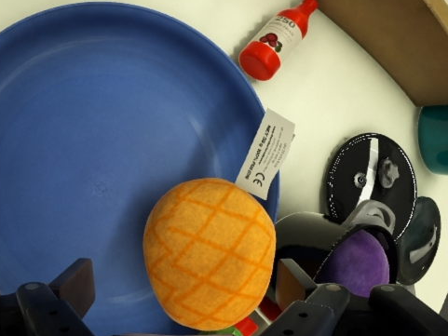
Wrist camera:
Question: what's the side-to-side gap from the fingers to the pineapple plushie near column 229, row 233
A: left: 2.3 cm
B: right: 2.3 cm
Answer: B

Question: what's the in-plane offset to the surface at column 186, row 211 from the tool tip's line
A: right: 0.0 cm, then up: 2.8 cm
B: right: 0.0 cm, then down: 2.8 cm
Answer: A

Question: How far apart are the fingertips and the surface at column 305, row 215?
A: 67.5 cm
B: 23.0 cm
C: 13.4 cm
D: 39.4 cm
Answer: C

Question: side-to-side offset of the surface at column 66, row 238 from fingertips
A: left: 8.7 cm
B: right: 8.7 cm
Answer: A

Question: What's the approach-axis offset to the pineapple plushie near column 229, row 233 from the fingertips?
A: 1.2 cm
B: 2.5 cm
Answer: A

